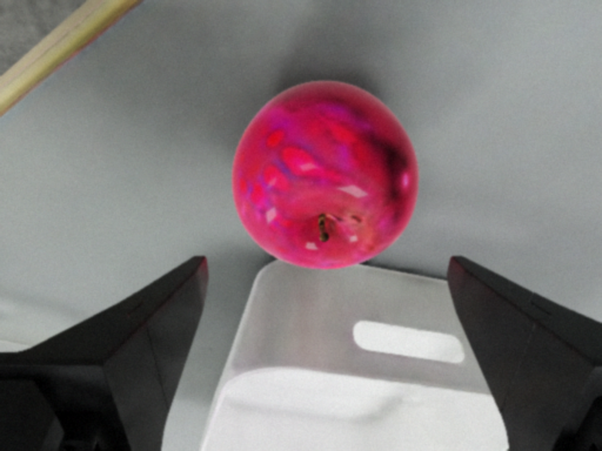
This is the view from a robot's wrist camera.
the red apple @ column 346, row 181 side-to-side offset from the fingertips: Right: 7 millimetres.
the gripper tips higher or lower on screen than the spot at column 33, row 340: Higher.
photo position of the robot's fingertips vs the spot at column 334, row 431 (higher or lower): Higher.
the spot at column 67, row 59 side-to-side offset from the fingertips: Left: 116 millimetres.
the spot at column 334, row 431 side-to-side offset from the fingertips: Right: 27 millimetres.
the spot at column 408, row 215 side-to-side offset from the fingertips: Right: 35 millimetres.
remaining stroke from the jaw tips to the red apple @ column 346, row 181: 21 millimetres.
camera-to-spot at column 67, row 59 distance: 220 millimetres.
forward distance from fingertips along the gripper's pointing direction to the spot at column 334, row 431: 172 millimetres.
